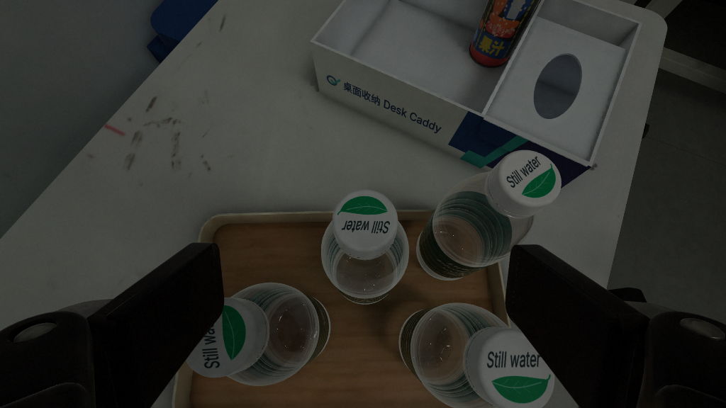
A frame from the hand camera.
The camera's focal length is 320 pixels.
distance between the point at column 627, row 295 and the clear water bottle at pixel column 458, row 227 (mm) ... 778
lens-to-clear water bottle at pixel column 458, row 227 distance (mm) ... 202
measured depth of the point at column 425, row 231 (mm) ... 277
